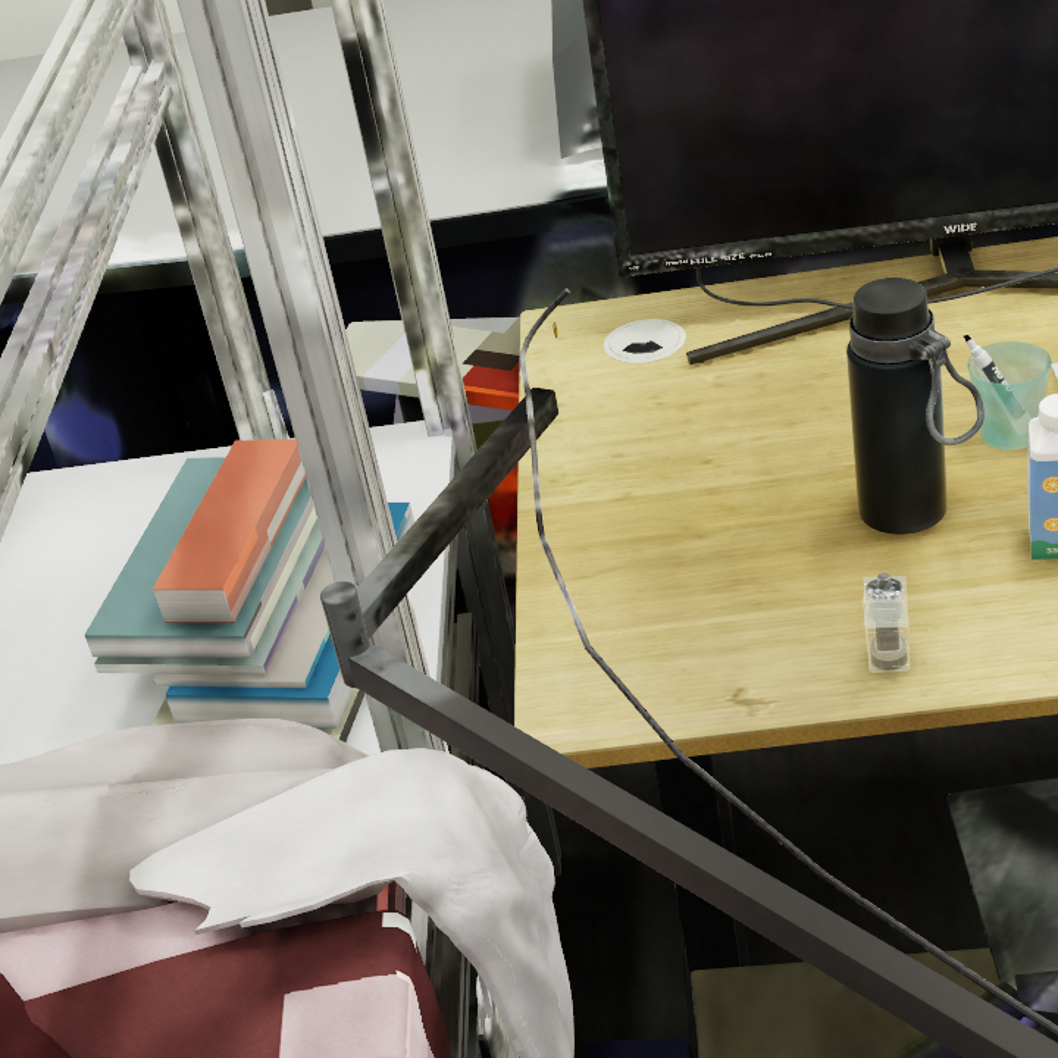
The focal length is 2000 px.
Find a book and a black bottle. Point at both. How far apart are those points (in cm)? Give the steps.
Book: at (278, 631), depth ≈ 185.4 cm
Black bottle: at (883, 466), depth ≈ 181.0 cm
Difference in the image plane ≈ 57.3 cm
Depth difference = 185.4 − 181.0 = 4.4 cm
Total distance = √(difference in the image plane² + depth difference²) = √(57.3² + 4.4²) = 57.5 cm
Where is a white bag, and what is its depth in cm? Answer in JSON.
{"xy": [360, 826], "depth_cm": 147.3}
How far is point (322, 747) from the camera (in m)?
1.69
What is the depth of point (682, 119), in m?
2.12
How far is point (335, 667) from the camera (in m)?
1.83
